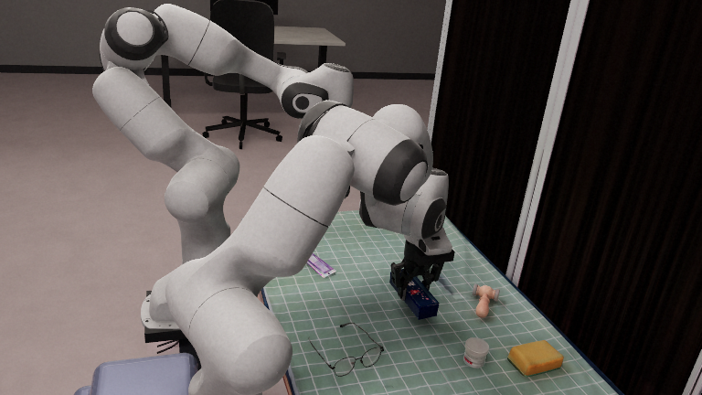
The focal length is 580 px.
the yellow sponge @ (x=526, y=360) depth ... 1.29 metres
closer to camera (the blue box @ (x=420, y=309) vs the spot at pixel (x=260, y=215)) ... the spot at pixel (x=260, y=215)
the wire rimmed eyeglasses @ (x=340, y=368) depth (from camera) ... 1.23 metres
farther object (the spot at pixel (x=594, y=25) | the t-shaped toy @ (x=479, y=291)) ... the t-shaped toy @ (x=479, y=291)
